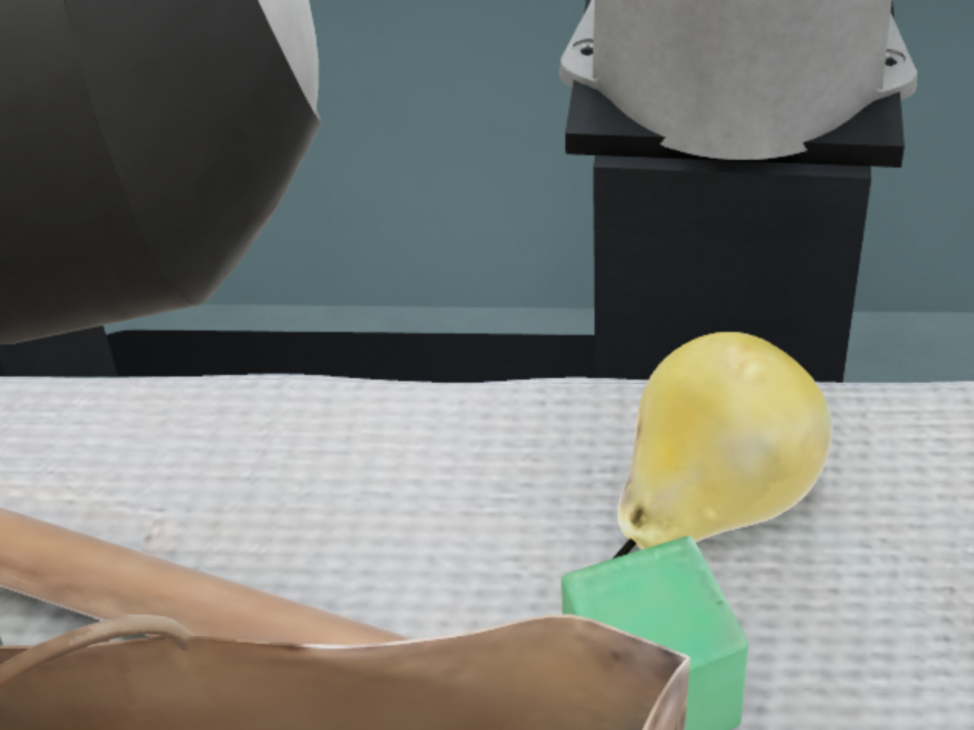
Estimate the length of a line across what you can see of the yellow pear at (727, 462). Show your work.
Actual size ≈ 7.9 cm
Opposite edges: (712, 536), (753, 336)
Size in pixels = √((753 − 712)² + (536 − 336)²) = 204 px
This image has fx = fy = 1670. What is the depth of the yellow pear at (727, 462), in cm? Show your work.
Depth = focal length × actual size ÷ size in pixels = 1670 × 7.9 ÷ 204 = 64.7 cm
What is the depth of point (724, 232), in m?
0.87
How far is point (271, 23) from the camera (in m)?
0.25
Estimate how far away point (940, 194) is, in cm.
196.8
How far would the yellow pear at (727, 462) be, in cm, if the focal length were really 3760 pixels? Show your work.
Depth = focal length × actual size ÷ size in pixels = 3760 × 7.9 ÷ 204 = 145.6 cm
